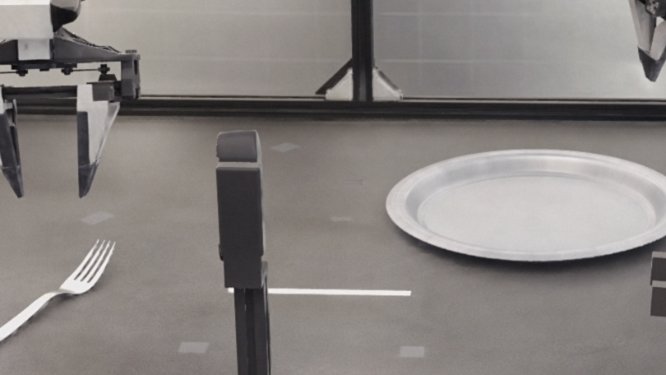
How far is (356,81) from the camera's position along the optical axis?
2.102 meters

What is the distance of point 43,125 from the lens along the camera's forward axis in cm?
213.0

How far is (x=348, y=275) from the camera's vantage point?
176.5 centimetres

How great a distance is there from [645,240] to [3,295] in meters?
0.530

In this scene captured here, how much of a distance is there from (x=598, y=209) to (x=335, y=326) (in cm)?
32.5

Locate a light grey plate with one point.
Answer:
(595, 210)

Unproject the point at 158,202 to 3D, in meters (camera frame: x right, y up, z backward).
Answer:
(-0.158, -0.014, -1.929)

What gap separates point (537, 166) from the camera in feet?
6.452

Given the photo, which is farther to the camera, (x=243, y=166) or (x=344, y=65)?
(x=344, y=65)

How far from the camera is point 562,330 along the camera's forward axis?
1.656m

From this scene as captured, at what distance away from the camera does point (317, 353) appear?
163.0 cm

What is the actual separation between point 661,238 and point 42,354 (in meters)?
0.541

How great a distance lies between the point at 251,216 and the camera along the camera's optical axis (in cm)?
133.8

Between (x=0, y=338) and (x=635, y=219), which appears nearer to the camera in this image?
(x=0, y=338)

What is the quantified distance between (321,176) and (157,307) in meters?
0.311

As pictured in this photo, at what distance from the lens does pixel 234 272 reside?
1.353 meters

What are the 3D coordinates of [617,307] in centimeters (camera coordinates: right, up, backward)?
(22.5, -9.6, -169.1)

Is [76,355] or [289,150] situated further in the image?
[289,150]
